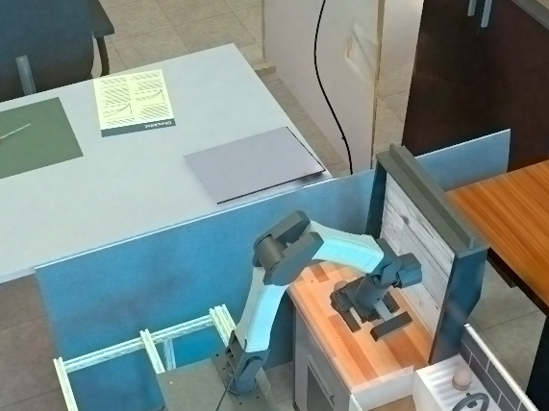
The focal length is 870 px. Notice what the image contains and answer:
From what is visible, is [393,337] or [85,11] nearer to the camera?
[393,337]

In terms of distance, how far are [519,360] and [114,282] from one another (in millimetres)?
1310

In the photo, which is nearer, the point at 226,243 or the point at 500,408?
the point at 500,408

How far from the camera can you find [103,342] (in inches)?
88.32

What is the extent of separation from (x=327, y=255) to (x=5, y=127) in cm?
118.4

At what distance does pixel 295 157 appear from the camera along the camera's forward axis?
7.585 ft

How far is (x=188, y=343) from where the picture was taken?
2441 millimetres

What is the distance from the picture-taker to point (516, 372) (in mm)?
2683

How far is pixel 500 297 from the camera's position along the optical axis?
9.516ft

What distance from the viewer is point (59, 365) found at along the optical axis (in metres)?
1.971

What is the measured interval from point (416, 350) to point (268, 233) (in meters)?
0.589

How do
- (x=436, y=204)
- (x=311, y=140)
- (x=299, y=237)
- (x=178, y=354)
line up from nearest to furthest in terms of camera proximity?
(x=299, y=237) < (x=436, y=204) < (x=178, y=354) < (x=311, y=140)

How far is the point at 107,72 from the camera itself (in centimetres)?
306.0

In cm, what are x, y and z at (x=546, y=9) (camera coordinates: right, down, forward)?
(72.6, -52.6, 241.5)

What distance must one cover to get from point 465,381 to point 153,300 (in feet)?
2.578

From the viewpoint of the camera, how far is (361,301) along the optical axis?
1907 mm

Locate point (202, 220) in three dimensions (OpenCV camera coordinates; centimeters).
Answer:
(-17.8, 3.7, 214.1)
